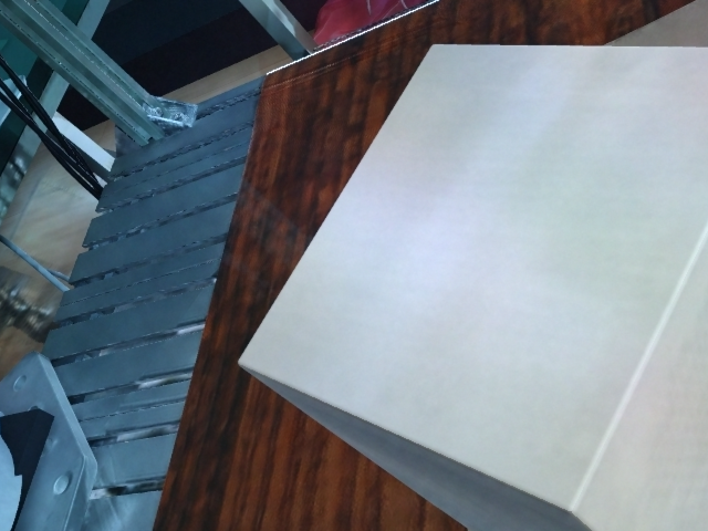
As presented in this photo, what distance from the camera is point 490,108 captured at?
0.132m

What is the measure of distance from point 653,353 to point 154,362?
615 mm

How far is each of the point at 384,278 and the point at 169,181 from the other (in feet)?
2.333

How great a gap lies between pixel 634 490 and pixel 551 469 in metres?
0.011

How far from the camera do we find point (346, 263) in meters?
0.132

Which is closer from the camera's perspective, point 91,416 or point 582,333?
point 582,333

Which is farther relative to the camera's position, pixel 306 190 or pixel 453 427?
pixel 306 190

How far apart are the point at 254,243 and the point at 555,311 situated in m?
0.590

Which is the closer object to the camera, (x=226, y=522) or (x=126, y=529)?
(x=226, y=522)

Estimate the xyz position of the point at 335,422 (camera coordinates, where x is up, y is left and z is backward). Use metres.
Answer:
(-0.022, 0.003, -0.132)

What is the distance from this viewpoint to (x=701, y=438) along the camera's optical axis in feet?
0.354

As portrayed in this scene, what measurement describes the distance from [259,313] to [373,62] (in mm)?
225

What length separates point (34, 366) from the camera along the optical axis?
742 millimetres

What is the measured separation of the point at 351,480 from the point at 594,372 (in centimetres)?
42.9

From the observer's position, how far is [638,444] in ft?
0.321

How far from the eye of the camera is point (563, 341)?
0.103 m

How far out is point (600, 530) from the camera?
96 mm

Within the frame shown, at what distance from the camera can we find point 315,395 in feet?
0.397

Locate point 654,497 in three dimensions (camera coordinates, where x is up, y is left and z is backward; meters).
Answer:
(-0.026, -0.034, -0.103)

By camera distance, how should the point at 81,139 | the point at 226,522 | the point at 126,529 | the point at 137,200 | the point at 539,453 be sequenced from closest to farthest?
the point at 539,453, the point at 226,522, the point at 126,529, the point at 137,200, the point at 81,139

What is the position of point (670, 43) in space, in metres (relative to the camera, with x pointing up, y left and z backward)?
(0.129, -0.184, -0.534)

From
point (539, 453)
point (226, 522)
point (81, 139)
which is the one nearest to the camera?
point (539, 453)

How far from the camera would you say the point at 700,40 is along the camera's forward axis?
522mm
